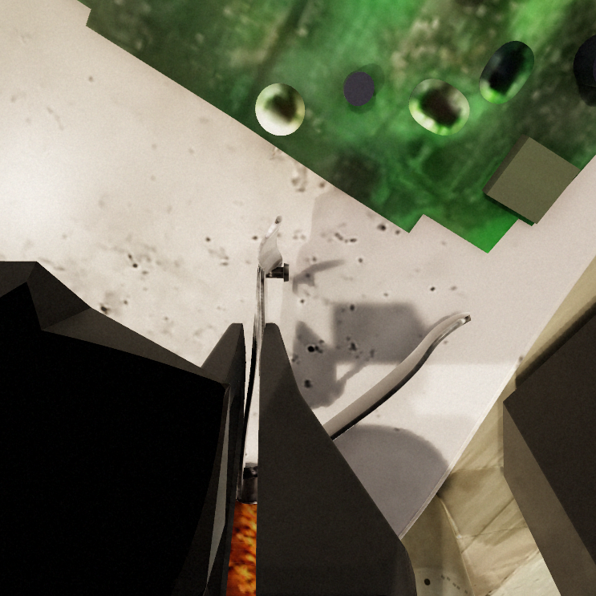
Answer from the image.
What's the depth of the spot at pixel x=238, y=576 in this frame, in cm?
The depth is 16.8 centimeters.
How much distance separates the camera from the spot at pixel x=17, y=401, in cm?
About 2.3 centimeters from the camera.
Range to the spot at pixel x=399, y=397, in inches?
The spot at pixel x=399, y=397 sits about 7.1 inches away.
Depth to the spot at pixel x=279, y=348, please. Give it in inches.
Estimated at 4.7 inches.
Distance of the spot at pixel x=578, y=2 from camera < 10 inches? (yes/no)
Yes
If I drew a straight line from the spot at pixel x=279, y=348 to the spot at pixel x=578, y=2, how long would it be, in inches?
Somewhere around 4.3 inches.
